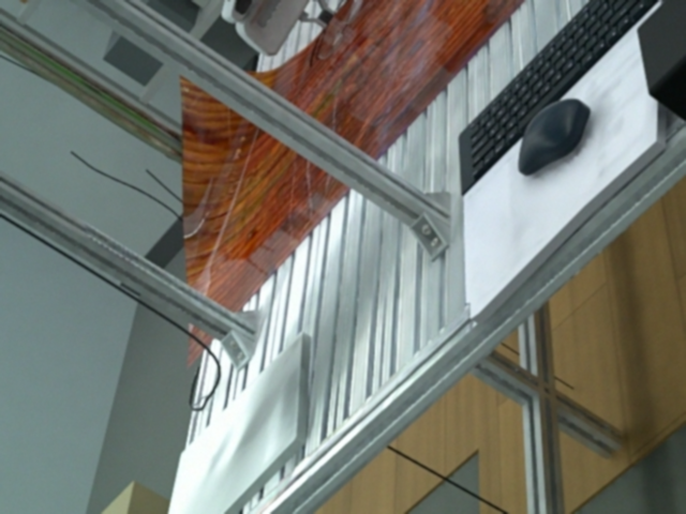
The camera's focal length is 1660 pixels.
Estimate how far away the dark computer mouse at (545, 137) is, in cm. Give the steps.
Actual size ~ 8.1 cm
Endpoints: (520, 151), (590, 113)
Apparent size = sqrt((590 - 520)**2 + (151 - 113)**2) = 80 px
Distance from the camera = focal length * actual size / apparent size = 1660 * 8.1 / 80 = 168.1 cm
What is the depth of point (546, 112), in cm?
161.1
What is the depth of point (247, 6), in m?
2.494
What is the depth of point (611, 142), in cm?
154.4
